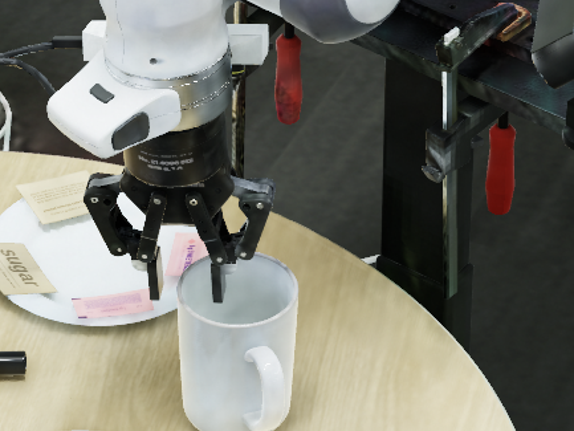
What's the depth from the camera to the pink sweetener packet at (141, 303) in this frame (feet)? about 8.4 ft
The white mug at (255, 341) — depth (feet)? about 7.8 ft
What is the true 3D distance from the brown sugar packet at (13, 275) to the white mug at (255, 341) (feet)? about 0.9 ft
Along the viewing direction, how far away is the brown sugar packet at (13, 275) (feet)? about 8.5 ft
